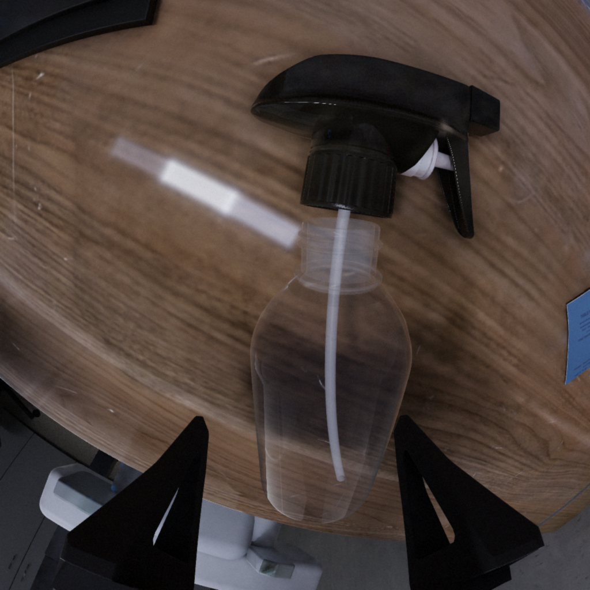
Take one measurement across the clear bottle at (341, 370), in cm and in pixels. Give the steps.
True span ~ 5.2 cm
Edges: (251, 370), (410, 370)
Span in the image = 410 - 251 = 159 px
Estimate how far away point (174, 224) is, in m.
0.12
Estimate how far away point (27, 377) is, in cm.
16.5
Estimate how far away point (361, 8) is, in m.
0.08
